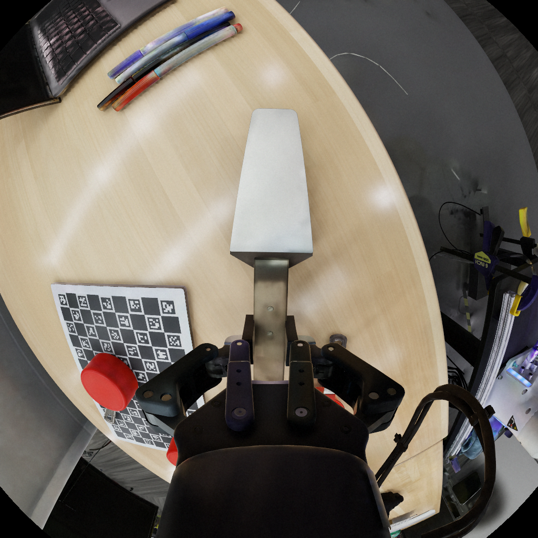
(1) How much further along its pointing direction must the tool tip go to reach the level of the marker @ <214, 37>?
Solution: 3.7 cm.
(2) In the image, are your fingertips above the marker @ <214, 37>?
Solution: No.
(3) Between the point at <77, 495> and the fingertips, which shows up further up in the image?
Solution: The fingertips.
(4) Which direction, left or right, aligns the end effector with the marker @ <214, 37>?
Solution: Left.
